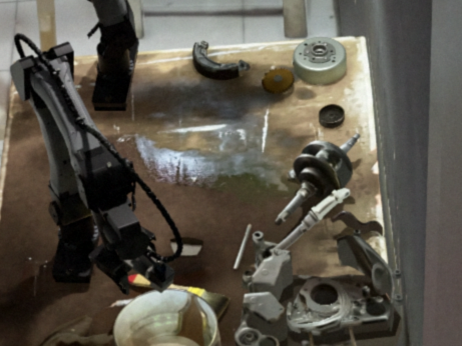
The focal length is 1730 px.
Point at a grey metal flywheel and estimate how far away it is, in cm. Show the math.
Pixel: (316, 58)
Opposite edges: (292, 60), (346, 60)
Span in pixels = 346 − 292 = 54 px
Physical span ≈ 10.6 cm
Distance from the camera = focal length × physical span / span in pixels = 1730 × 10.6 / 54 = 339.6 cm
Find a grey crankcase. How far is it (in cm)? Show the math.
Pixel: (276, 297)
Opposite edges: (248, 292), (397, 312)
Span in pixels = √((397 − 248)² + (312 − 292)²) = 150 px
Physical span ≈ 25.9 cm
Distance from the camera = focal length × physical span / span in pixels = 1730 × 25.9 / 150 = 298.7 cm
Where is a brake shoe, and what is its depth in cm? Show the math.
Pixel: (208, 66)
Opposite edges: (192, 52), (239, 76)
Span in pixels = √((239 − 192)² + (76 − 52)²) = 53 px
Physical span ≈ 10.9 cm
Distance from the camera = focal length × physical span / span in pixels = 1730 × 10.9 / 53 = 355.8 cm
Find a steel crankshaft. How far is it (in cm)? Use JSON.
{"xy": [321, 160], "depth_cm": 311.4}
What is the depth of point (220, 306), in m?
3.03
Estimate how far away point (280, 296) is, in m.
3.00
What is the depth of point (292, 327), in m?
2.93
